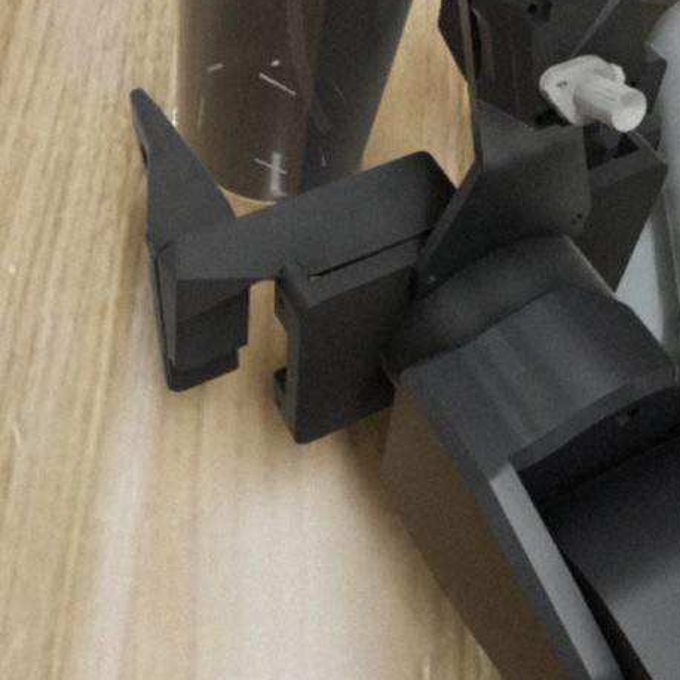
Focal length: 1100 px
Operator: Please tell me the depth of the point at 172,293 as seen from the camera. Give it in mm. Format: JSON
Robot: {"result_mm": 243}
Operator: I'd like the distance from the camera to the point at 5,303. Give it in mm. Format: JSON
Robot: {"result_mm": 329}
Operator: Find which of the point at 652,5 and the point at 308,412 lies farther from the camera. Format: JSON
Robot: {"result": "point at 652,5"}
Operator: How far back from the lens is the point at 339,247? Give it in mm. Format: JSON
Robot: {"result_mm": 246}
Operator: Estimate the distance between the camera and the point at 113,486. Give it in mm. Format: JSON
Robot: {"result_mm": 313}
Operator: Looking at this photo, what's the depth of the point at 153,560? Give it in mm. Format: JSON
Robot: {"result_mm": 307}
